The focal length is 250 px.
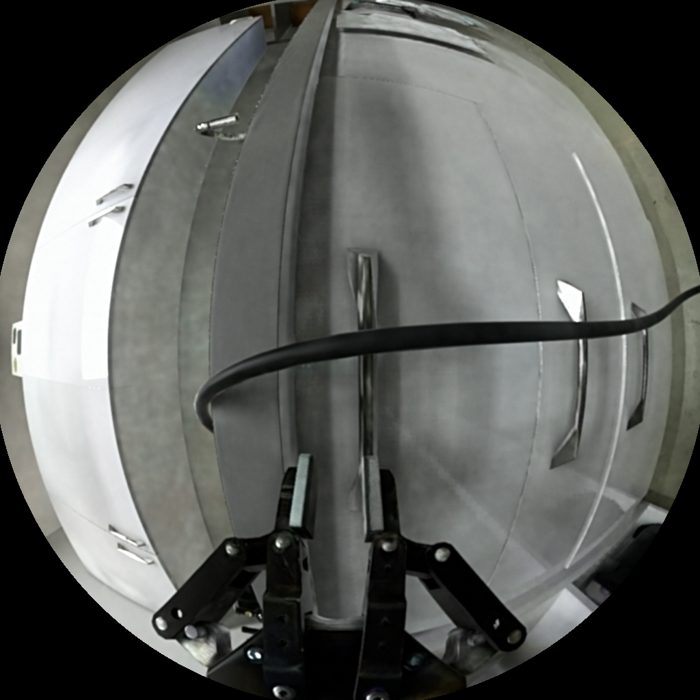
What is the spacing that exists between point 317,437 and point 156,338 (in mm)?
755

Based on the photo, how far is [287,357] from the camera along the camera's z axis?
0.265 ft

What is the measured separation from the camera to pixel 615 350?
17.2 centimetres

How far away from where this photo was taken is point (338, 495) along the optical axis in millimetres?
148

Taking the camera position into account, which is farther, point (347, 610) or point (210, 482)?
point (210, 482)

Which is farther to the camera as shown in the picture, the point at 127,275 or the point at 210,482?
the point at 210,482

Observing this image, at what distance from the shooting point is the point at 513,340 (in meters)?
0.07

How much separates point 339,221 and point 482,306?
116mm

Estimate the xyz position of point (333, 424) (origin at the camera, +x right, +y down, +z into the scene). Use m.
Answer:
(-0.010, 0.046, 0.148)

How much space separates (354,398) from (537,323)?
0.358 feet

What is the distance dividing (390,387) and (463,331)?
84 mm

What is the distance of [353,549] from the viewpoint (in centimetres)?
14.8

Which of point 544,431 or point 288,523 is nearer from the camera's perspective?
point 288,523

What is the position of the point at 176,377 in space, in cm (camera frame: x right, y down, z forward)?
(-61.6, 9.6, 72.4)

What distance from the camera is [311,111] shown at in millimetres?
169

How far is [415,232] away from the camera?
15.4 cm

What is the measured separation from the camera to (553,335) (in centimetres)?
7.3
